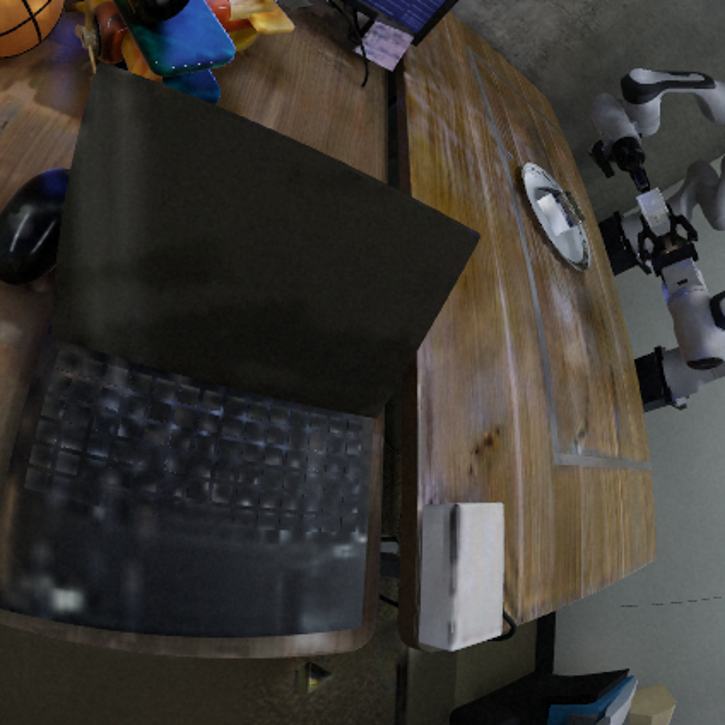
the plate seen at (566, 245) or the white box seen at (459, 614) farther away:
The plate.
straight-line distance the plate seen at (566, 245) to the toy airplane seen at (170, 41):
32 inches.
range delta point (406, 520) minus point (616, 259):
-33 inches.
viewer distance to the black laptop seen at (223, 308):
12 inches.
